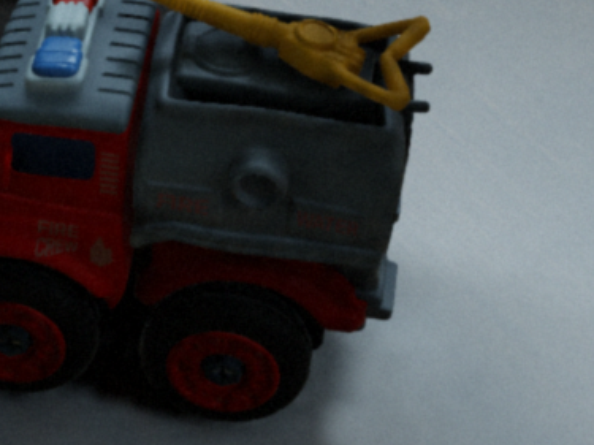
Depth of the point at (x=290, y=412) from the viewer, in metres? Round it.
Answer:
0.41
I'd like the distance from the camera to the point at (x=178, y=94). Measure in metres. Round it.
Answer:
0.39
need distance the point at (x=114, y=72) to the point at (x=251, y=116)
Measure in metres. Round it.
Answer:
0.03
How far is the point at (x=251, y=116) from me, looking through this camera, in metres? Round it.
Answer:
0.37
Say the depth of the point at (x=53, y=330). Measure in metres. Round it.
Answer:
0.39
